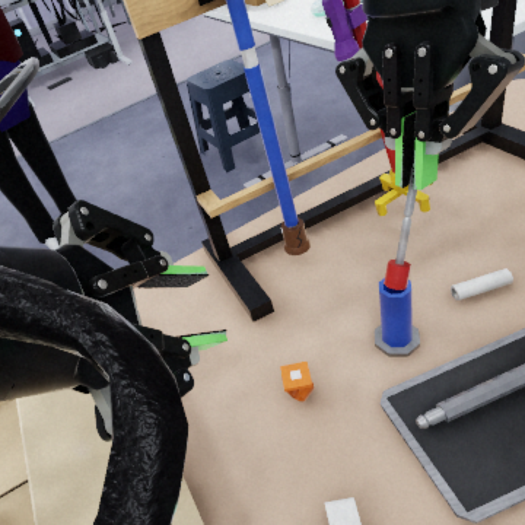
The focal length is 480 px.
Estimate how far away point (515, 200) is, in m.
0.63
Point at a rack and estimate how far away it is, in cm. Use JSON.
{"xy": [257, 305], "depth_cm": 57.9}
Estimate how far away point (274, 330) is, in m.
0.57
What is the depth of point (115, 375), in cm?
15.0
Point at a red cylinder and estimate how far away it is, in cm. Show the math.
Location: (398, 282)
Edge pixels: (394, 288), (414, 189)
Size in the image = sqrt((414 - 394)**2 + (288 - 189)**2) = 101 px
Actual size ~ 8.4 cm
Depth = focal length * actual size / size in the image = 480 * 8.4 / 101 = 39.9 cm
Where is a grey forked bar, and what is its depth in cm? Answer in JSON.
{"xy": [487, 393], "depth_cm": 42.6}
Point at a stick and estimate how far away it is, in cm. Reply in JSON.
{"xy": [263, 104], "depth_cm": 50.0}
